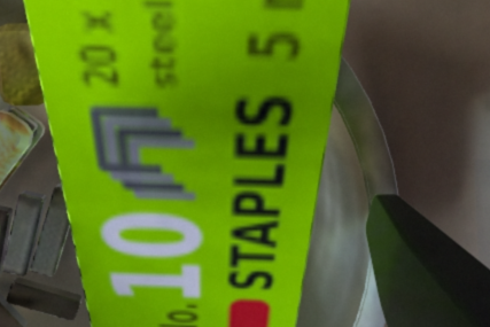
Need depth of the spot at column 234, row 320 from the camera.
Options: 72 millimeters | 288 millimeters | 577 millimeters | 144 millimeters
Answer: 144 millimeters
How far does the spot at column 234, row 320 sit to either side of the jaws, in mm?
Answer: 13 millimeters to the right.
